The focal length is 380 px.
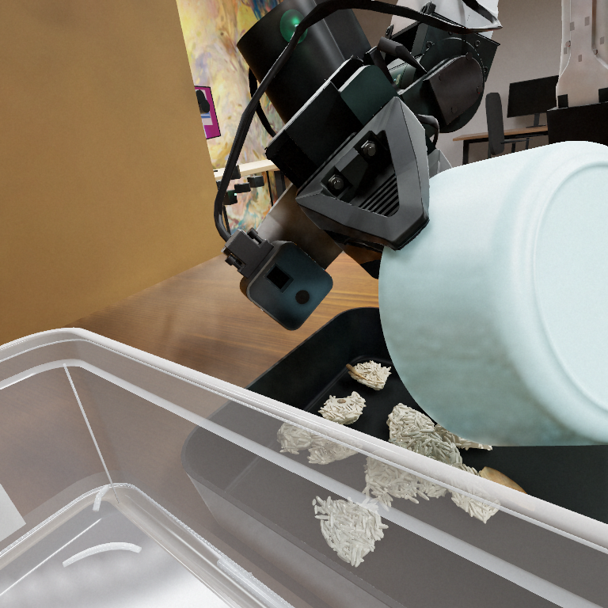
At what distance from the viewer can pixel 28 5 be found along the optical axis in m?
0.40

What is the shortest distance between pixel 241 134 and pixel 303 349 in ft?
0.47

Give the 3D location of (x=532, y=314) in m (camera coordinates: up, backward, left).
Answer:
(-0.003, -0.102, -0.062)

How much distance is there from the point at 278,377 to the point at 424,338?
13.2 cm

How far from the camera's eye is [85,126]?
0.47m

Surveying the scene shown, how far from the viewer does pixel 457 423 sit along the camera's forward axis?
135mm

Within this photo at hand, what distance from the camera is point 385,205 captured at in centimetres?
15.2

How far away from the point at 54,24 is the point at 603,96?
1.848ft

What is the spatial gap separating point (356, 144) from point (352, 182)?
0.67 inches

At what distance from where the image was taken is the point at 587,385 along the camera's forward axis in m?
0.11

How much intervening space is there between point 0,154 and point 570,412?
1.718 ft

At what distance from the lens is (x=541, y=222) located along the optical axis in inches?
4.14

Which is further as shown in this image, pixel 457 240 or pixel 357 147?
pixel 357 147

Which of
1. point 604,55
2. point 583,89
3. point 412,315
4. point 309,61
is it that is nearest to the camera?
point 412,315

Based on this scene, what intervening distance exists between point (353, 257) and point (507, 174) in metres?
0.10

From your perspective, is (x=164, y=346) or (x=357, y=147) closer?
(x=357, y=147)

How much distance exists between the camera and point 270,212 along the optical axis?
226 mm

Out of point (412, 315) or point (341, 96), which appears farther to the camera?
point (341, 96)

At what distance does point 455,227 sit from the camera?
11.8 centimetres

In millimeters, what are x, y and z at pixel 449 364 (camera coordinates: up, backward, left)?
(-19, -120, -47)

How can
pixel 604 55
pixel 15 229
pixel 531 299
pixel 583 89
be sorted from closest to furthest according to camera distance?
pixel 531 299 < pixel 604 55 < pixel 583 89 < pixel 15 229

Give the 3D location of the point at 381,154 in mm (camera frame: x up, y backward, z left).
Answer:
(70, -175, -36)

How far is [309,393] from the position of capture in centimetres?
26.2
